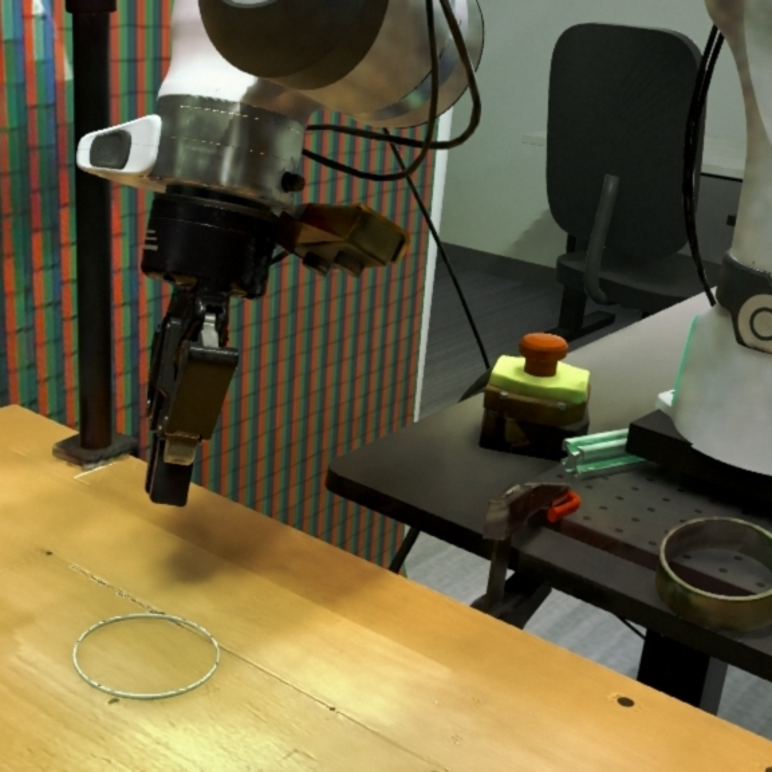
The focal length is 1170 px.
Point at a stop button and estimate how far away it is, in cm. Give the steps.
Pixel: (540, 412)
Edges: (528, 456), (549, 333)
Apparent span = sqrt((549 - 528)^2 + (456 - 333)^2) = 125 px
True span ≈ 10.6 cm
Depth = focal length * true span / apparent span = 1170 * 10.6 / 125 = 99.2 cm
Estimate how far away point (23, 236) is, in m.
1.255
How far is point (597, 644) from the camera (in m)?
2.280
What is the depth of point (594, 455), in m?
0.905
